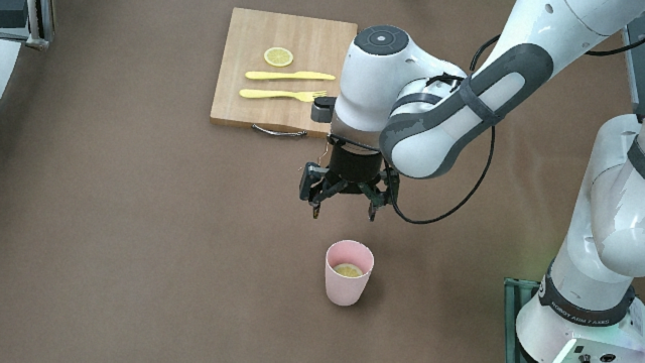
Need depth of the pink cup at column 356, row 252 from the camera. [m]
1.6 metres
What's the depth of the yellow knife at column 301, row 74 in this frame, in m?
1.9 metres
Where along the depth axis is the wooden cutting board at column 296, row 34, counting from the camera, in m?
2.0 metres
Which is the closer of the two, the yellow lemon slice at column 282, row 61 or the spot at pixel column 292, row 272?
the spot at pixel column 292, row 272
